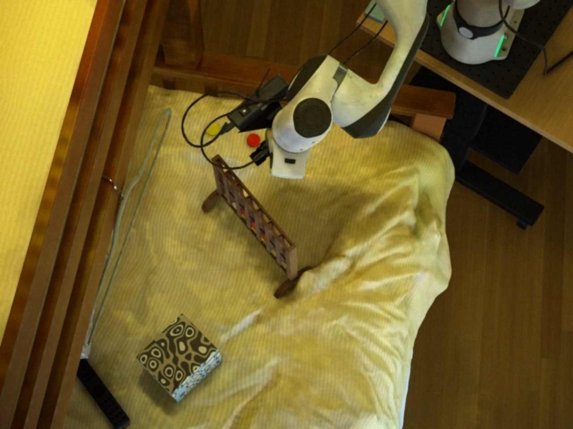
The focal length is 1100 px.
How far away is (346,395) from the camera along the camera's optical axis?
7.562 ft

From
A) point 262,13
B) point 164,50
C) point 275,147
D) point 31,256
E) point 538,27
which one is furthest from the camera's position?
point 262,13

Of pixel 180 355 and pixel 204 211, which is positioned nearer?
pixel 180 355

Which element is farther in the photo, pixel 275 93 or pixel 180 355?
pixel 180 355

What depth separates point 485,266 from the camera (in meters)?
3.285

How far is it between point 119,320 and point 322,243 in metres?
0.473

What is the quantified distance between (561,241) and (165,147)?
54.61 inches

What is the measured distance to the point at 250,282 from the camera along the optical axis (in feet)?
7.943

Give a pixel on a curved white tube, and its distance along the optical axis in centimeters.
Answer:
(119, 212), 180.3 centimeters

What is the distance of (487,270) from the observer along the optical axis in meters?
3.280

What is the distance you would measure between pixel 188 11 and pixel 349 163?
0.520m

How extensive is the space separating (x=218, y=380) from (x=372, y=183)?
552mm

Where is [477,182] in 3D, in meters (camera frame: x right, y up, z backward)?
(0.569, 0.094, -3.288)

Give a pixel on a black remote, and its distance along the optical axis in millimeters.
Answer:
(108, 400), 2298 millimeters

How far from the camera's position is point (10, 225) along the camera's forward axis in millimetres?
1488

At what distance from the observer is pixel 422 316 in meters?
2.555

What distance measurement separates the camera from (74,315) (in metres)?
1.662

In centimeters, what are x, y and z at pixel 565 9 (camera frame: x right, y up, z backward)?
(66.7, 49.0, -263.6)

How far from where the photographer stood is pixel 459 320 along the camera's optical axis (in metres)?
3.221

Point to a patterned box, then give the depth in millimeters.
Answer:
(174, 346), 2257 millimeters

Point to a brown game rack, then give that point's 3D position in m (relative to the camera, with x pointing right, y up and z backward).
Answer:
(280, 248), at (-0.012, -0.070, -2.264)
